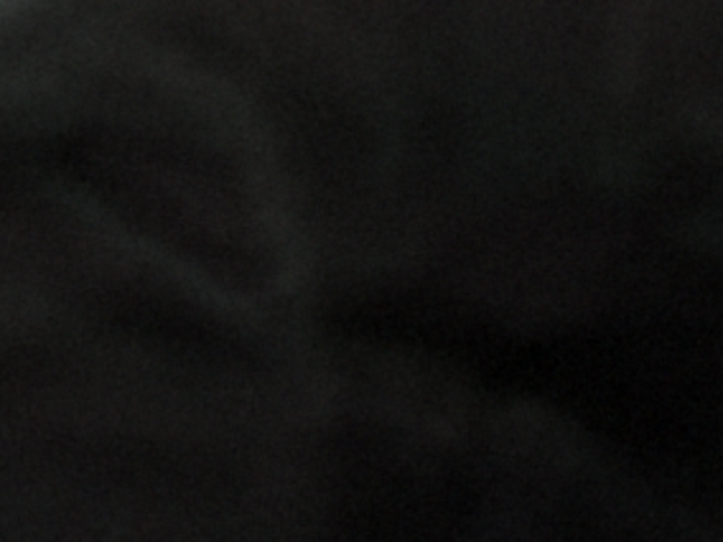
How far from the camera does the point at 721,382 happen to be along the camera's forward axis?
0.135 m

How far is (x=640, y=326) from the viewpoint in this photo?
5.51 inches

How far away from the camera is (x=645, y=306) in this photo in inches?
5.32

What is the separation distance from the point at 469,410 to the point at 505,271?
34 millimetres

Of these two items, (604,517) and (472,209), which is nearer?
(472,209)

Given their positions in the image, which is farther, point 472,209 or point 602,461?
point 602,461

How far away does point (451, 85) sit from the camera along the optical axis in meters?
0.100

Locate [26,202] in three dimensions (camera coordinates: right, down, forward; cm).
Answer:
(-3.4, -0.7, 8.3)

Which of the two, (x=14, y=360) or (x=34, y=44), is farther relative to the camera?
(x=14, y=360)

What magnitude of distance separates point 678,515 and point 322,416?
0.057 metres

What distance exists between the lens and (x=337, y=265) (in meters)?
0.125

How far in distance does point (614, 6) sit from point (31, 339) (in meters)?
0.092

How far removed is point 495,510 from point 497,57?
0.092 meters

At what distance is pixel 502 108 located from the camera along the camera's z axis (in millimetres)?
103

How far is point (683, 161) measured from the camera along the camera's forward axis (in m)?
0.113

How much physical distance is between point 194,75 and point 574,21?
0.047m

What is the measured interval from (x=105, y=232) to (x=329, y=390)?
0.189ft

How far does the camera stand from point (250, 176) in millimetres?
89

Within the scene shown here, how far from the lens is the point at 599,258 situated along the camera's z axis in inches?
4.96

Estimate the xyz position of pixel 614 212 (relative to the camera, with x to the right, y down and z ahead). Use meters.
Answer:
(0.032, -0.007, 0.116)

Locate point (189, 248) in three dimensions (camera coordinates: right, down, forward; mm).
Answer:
(-23, -3, 111)
